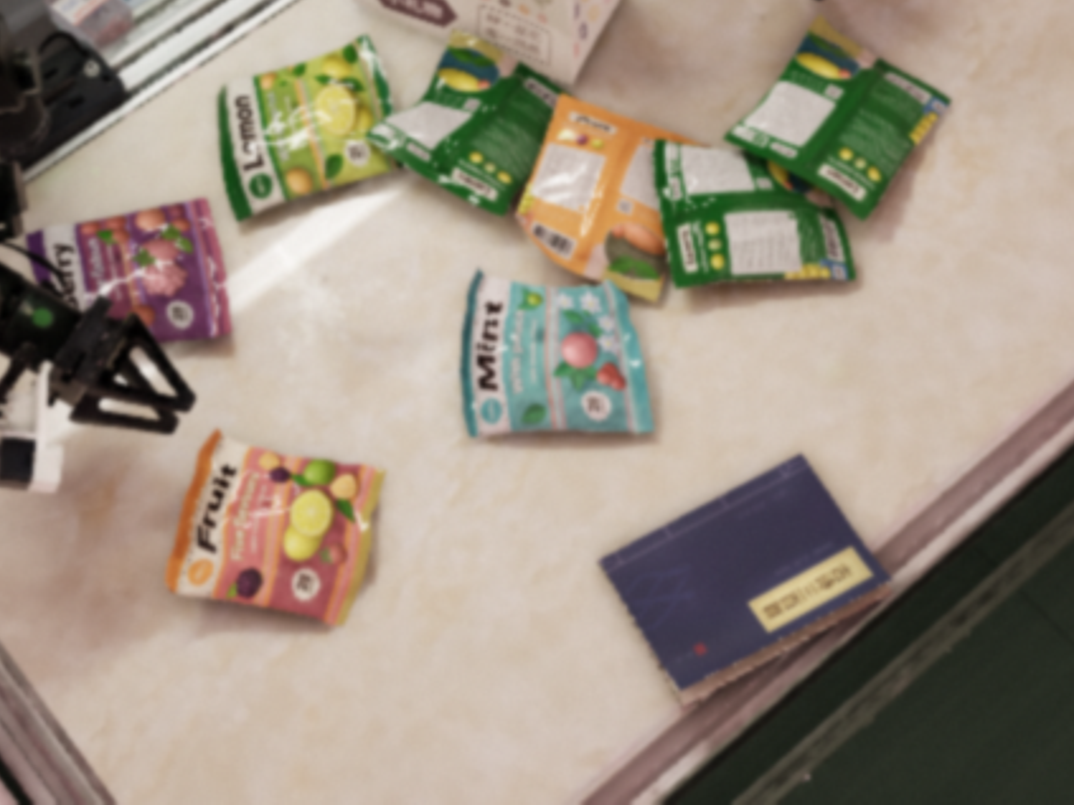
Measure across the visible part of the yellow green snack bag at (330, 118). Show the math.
Actual size ≈ 15.4 cm
Opposite edges: (221, 155), (390, 99)
Apparent size = √((390 − 221)² + (155 − 99)²) = 178 px
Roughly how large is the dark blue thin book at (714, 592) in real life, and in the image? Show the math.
Actual size ≈ 18.5 cm
Opposite edges: (638, 634), (847, 520)
Apparent size = √((847 − 638)² + (634 − 520)²) = 238 px
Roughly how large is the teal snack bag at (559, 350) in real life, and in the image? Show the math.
Actual size ≈ 14.2 cm
Opposite edges: (462, 352), (639, 349)
Apparent size = √((639 − 462)² + (352 − 349)²) = 177 px
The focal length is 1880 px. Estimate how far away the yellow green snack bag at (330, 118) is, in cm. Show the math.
Distance from the camera = focal length × actual size / apparent size = 1880 × 15.4 / 178 = 162.7 cm
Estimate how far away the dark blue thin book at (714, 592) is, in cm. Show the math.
Distance from the camera = focal length × actual size / apparent size = 1880 × 18.5 / 238 = 146.1 cm
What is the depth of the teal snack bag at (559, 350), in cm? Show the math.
Distance from the camera = focal length × actual size / apparent size = 1880 × 14.2 / 177 = 150.8 cm
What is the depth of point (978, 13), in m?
1.67
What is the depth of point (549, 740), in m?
1.39
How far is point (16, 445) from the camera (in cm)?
135.9
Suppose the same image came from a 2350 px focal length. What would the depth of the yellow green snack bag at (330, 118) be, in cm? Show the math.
Distance from the camera = focal length × actual size / apparent size = 2350 × 15.4 / 178 = 203.3 cm
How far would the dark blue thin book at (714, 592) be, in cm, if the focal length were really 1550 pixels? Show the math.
Distance from the camera = focal length × actual size / apparent size = 1550 × 18.5 / 238 = 120.5 cm
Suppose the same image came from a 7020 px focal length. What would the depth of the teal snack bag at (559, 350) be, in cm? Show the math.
Distance from the camera = focal length × actual size / apparent size = 7020 × 14.2 / 177 = 563.2 cm
